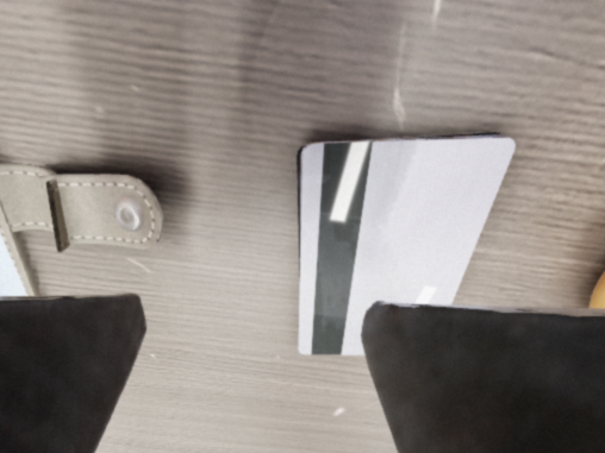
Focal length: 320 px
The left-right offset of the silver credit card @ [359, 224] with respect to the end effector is 0.031m to the right.
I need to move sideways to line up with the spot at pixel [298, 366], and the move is 0.017m to the right.
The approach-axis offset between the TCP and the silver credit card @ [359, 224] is 0.022m.
